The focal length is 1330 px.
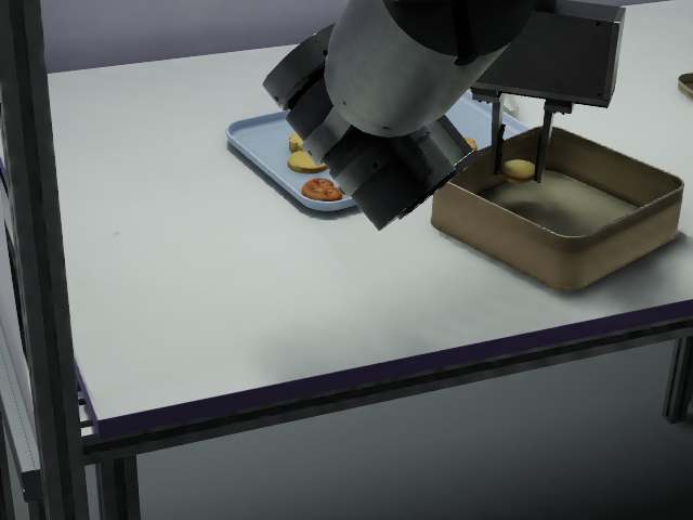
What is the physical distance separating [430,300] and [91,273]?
1.015ft

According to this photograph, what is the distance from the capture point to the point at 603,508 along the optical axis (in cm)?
208.8

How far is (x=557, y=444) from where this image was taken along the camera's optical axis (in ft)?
7.30

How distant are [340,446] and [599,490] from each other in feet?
1.39

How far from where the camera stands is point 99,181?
1.37m

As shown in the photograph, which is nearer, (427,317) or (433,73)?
(433,73)

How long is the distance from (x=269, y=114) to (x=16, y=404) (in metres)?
0.52

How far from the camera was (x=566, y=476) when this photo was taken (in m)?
2.15

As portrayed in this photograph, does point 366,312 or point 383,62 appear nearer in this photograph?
point 383,62

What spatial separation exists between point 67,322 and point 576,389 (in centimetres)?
155.9

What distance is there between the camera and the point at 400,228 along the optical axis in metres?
1.30

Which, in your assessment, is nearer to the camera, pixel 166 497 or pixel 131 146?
pixel 131 146

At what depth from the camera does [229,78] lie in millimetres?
1618

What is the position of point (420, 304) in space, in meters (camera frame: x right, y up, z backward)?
(0.066, -0.040, -1.182)

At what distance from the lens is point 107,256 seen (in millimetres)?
1243

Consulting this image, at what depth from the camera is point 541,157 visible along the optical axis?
1.30 m

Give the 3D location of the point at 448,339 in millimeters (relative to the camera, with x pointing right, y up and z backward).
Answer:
(87, -68, -1135)
